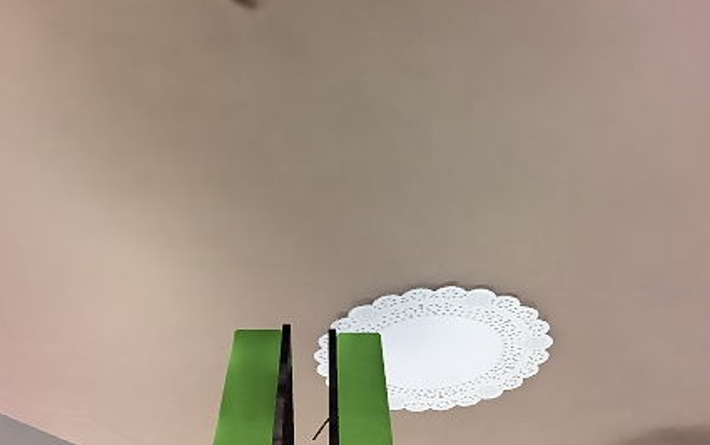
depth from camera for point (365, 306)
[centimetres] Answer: approx. 26.3cm
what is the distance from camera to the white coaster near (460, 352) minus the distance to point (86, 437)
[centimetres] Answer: approx. -5.1cm
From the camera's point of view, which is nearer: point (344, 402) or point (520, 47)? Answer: point (344, 402)
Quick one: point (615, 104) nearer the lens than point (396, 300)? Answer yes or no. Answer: yes
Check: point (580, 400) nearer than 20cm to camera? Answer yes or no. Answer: no
